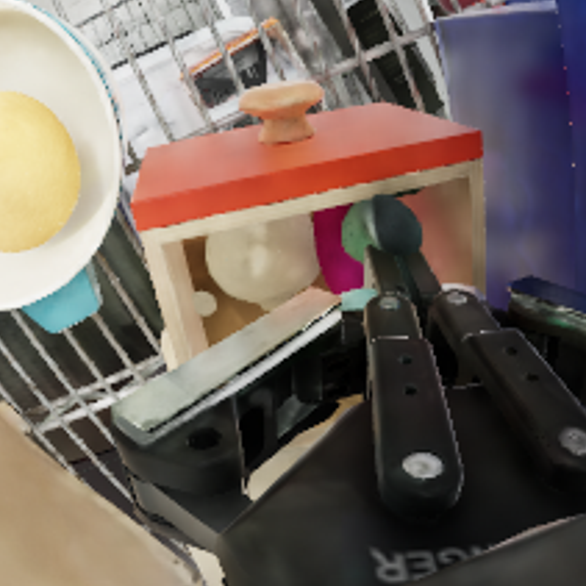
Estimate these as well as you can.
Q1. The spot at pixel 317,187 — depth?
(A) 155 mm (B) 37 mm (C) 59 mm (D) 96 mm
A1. A

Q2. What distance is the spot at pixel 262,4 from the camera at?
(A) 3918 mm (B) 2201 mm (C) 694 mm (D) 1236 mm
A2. C

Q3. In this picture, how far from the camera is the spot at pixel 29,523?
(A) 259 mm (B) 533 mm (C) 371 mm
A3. A

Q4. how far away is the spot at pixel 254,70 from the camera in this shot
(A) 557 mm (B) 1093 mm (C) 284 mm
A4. A

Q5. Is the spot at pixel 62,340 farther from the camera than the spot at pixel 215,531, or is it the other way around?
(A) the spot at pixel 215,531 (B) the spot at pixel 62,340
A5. B

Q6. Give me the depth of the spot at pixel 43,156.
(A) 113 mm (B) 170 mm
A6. B

